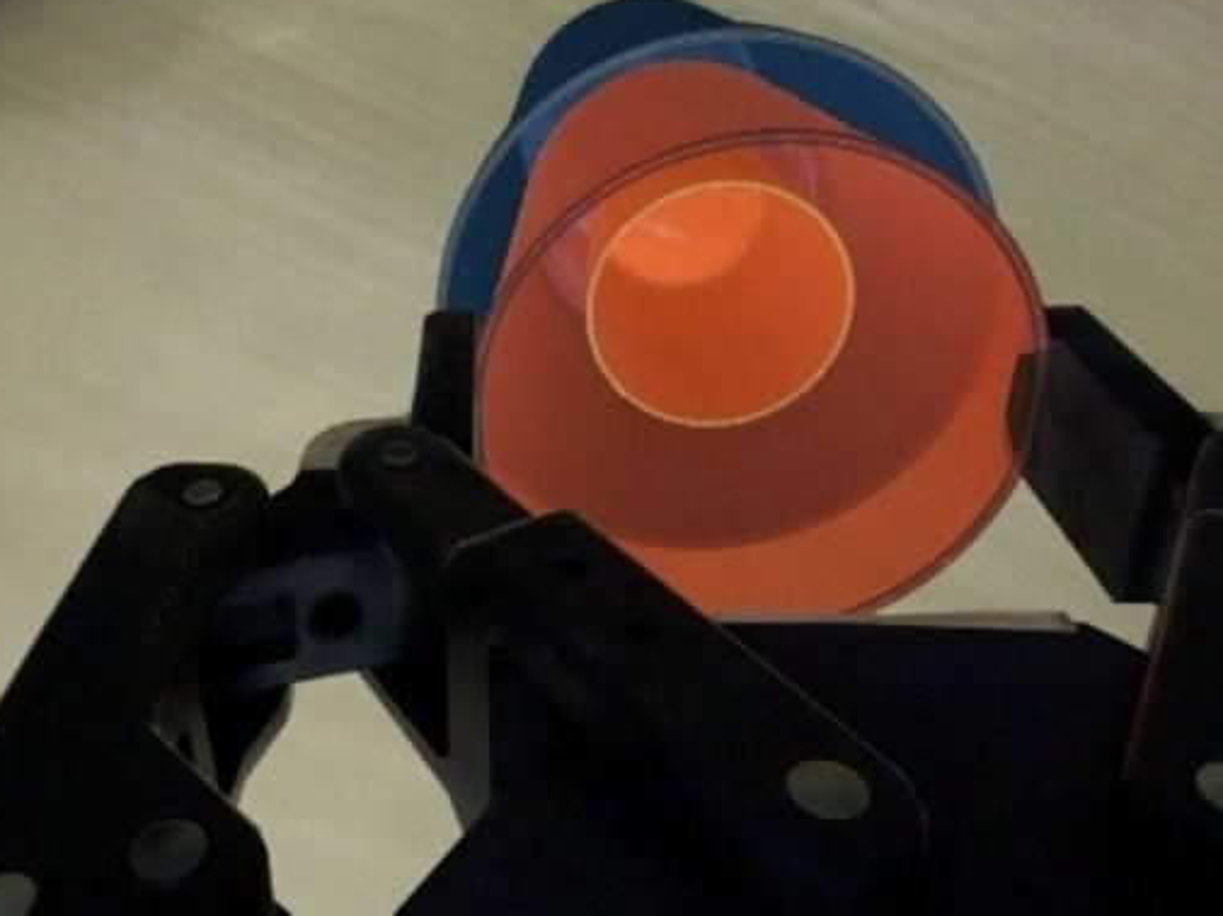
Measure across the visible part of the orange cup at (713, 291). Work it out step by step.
True size ≈ 4.2 cm
Edge pixels: (586, 334), (844, 248)
Apparent size = √((844 − 586)² + (334 − 248)²) = 272 px
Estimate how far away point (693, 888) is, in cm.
7.4
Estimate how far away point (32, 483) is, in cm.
34.4
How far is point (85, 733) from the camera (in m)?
0.09
